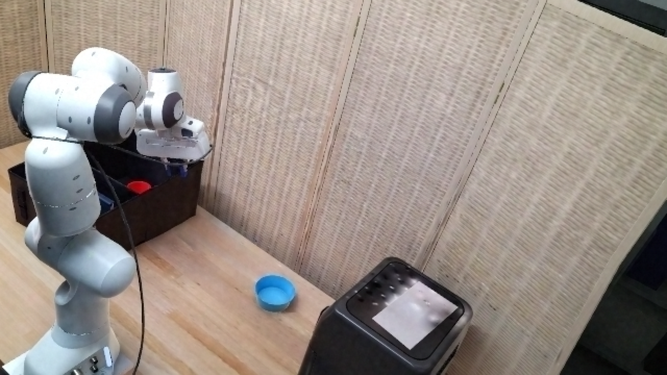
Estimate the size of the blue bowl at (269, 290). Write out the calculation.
True span ≈ 11.6 cm
Edge pixels: (256, 293), (294, 293)
Apparent span = 294 − 256 = 38 px
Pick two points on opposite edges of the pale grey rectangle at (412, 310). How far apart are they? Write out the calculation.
True span ≈ 11.1 cm
Edge pixels: (400, 296), (431, 331)
Apparent span = √((431 − 400)² + (331 − 296)²) = 47 px
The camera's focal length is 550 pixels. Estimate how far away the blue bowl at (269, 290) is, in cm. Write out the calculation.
Distance from the camera = focal length × true span / apparent span = 550 × 11.6 / 38 = 167.9 cm
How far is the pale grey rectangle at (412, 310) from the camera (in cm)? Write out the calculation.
Distance from the camera = focal length × true span / apparent span = 550 × 11.1 / 47 = 129.9 cm
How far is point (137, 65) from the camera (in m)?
1.972
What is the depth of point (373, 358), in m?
1.196
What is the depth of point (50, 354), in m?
1.216
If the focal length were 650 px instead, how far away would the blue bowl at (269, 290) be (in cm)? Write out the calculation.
Distance from the camera = focal length × true span / apparent span = 650 × 11.6 / 38 = 198.4 cm
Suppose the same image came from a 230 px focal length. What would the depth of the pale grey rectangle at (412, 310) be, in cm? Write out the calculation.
Distance from the camera = focal length × true span / apparent span = 230 × 11.1 / 47 = 54.3 cm
